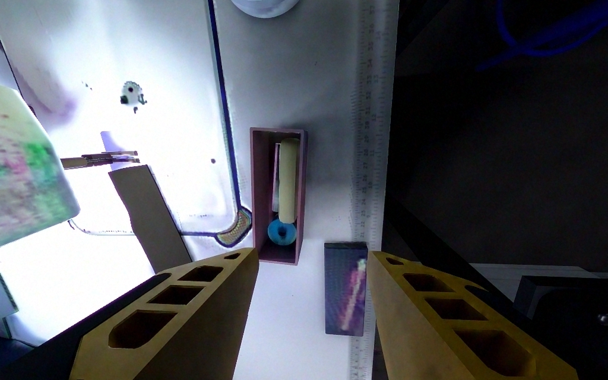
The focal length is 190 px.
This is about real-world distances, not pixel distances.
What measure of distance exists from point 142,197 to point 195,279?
0.150 meters

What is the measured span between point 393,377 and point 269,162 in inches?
5.38

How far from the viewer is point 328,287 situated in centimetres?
17.2

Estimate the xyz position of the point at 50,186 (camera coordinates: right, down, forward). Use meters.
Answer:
(-0.128, -0.002, 0.096)

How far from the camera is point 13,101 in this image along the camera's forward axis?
8.5 cm

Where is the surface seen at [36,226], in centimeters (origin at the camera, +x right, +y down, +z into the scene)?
(-12.8, 1.7, 9.1)

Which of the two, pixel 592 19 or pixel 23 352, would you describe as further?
pixel 592 19

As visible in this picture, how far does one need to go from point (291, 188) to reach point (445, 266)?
0.318 metres

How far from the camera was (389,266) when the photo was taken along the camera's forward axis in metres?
0.071

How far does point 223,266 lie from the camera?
0.071m

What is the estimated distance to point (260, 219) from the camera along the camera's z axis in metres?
0.143

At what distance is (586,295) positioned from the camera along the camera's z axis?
14.8 cm

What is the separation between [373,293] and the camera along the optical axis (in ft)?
0.274

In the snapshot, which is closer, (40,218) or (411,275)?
(411,275)

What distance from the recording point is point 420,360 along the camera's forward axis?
48 millimetres

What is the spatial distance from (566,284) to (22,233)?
1.151 feet

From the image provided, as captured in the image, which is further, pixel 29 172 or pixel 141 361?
pixel 29 172

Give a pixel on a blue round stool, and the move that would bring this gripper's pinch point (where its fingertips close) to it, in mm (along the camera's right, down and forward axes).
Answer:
[599, 16], offset (646, -413, 325)
